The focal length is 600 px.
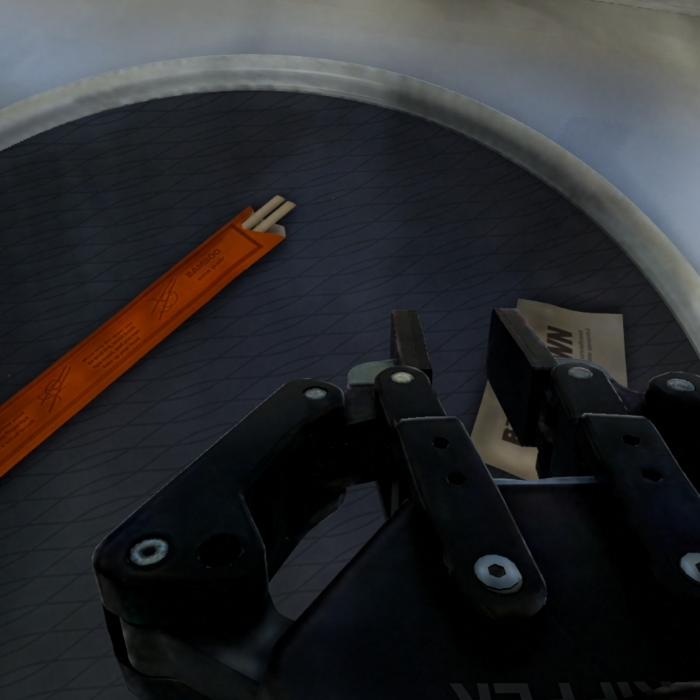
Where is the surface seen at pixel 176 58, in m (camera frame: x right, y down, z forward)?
(-0.101, -0.170, 0.345)

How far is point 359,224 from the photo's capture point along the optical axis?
288mm

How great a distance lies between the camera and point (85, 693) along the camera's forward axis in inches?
8.53

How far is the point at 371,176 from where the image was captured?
0.978 feet

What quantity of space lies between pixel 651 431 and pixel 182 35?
13.95 inches

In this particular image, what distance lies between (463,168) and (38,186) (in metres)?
0.21

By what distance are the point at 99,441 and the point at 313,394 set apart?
0.16 m

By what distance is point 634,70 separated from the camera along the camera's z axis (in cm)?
35.3

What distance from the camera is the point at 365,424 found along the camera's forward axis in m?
0.12

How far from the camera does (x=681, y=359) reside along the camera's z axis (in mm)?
269

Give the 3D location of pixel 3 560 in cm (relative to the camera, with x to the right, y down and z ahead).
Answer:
(-13.5, 8.2, 23.1)

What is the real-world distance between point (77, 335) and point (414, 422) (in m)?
0.21

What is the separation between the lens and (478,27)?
36.1 centimetres

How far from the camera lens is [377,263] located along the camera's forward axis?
281 millimetres

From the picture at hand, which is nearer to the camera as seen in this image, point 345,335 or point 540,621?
point 540,621

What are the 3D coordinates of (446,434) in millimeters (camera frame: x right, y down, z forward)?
(16, 14, 99)

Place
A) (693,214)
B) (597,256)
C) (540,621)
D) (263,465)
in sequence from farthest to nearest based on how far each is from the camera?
(693,214) → (597,256) → (263,465) → (540,621)

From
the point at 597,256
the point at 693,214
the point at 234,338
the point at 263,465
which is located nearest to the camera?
the point at 263,465

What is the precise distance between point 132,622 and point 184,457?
0.17m

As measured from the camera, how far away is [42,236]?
28.0 centimetres

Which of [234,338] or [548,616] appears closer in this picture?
[548,616]

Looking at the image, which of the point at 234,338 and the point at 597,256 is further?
the point at 597,256

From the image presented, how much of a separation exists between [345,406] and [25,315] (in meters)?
0.20
